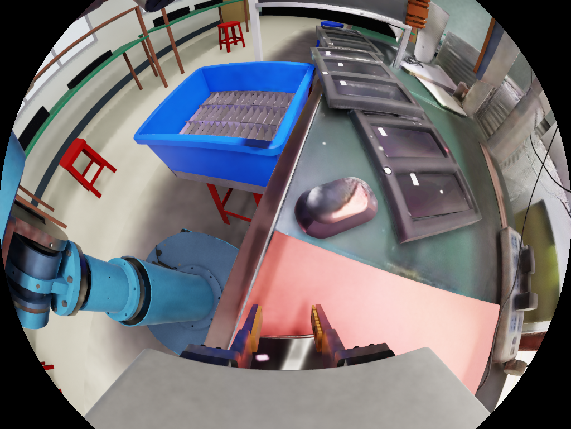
Say how far the point at (219, 263) is from the dark grey tray seen at (327, 43). Measure in centimeters. Format: JSON

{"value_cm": 88.1}

If you measured straight from the point at (328, 38) to the pinkish-brown strip seen at (494, 175) with a ruler, what would you get in centimeters? Format: JSON

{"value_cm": 69.4}

distance from camera to the white rectangular slab seen at (425, 75) in centimeters? Format: JSON

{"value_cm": 48.5}

Which is closer to where the photo was taken from, the dark grey tray seen at (327, 43) or the black tray seen at (393, 200)? Format: JSON

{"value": "black tray"}

Am I right that the point at (222, 367) is closer to the camera than the pinkish-brown strip seen at (494, 175), or not? Format: JSON

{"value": true}

